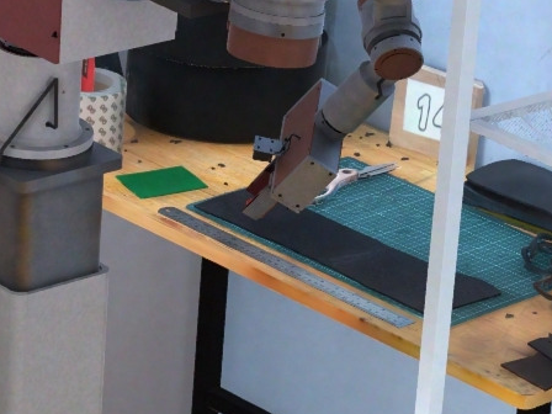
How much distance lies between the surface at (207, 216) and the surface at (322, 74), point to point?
~1.3 feet.
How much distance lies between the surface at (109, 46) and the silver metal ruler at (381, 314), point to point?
~1.8 feet.
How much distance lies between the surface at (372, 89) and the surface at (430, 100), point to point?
~1.5 feet.
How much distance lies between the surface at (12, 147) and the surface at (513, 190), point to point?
~2.6 feet.
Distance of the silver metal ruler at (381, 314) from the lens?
~12.8 feet.
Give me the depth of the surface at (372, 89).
~12.9 feet.
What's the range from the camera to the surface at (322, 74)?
~14.6 feet.
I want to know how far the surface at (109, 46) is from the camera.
~11.7 feet.
